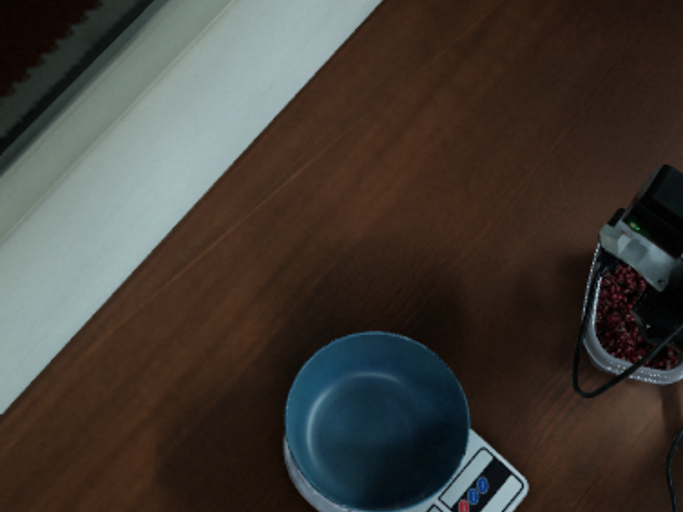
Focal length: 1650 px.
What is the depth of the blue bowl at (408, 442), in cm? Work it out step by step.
Actual size ≈ 16.6 cm
Edge pixels: (284, 422), (469, 422)
Size in the image = 469 - 284 = 185 px
Distance from the camera = focal length × actual size / size in the image = 1650 × 16.6 / 185 = 148.1 cm
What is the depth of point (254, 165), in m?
1.643
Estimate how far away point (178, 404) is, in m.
1.549
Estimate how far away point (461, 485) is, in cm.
154.8
